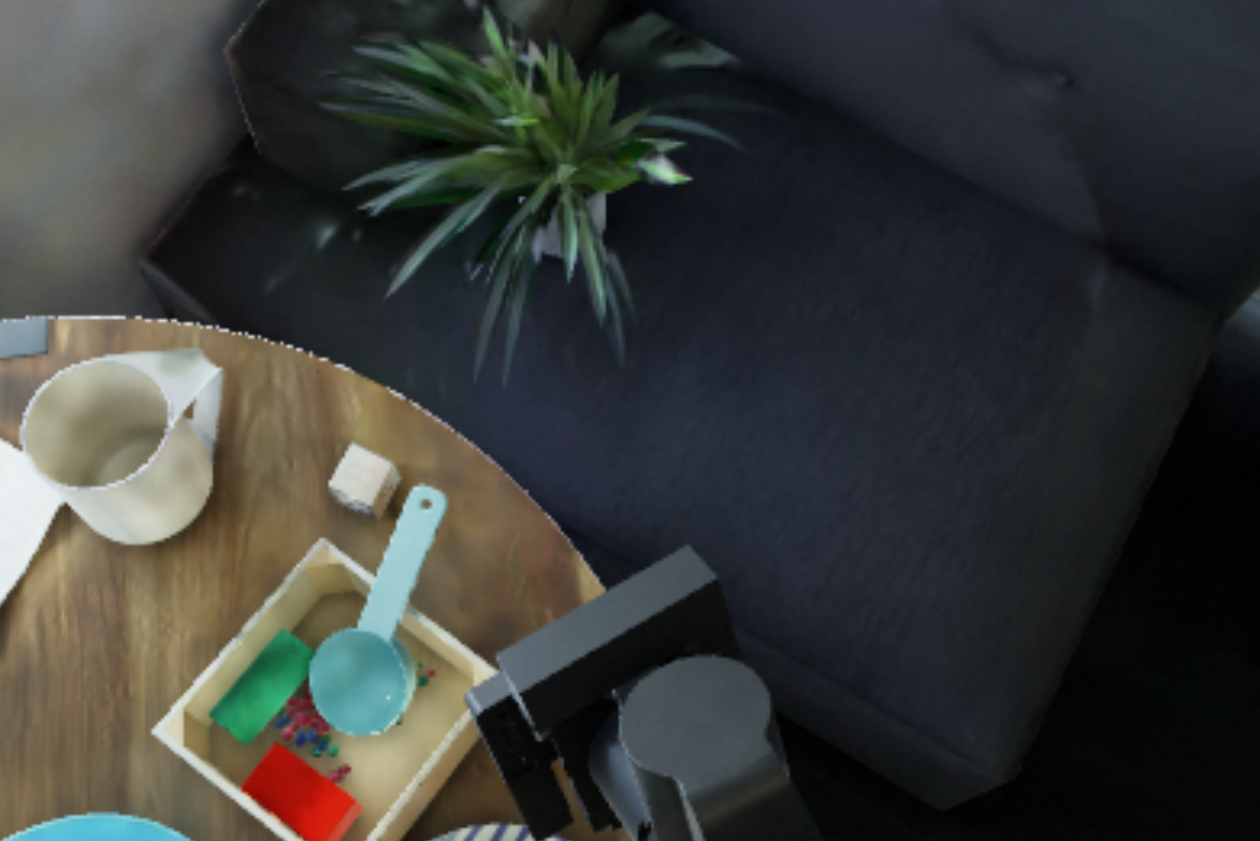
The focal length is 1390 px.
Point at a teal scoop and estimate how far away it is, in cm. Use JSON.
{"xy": [343, 687], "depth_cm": 79.8}
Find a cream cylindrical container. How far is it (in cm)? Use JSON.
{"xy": [136, 478], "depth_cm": 75.3}
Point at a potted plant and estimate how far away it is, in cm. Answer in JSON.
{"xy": [549, 120], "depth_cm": 145.3}
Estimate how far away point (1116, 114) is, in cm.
156.5
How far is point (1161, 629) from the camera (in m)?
1.928
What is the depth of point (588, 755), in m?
0.610
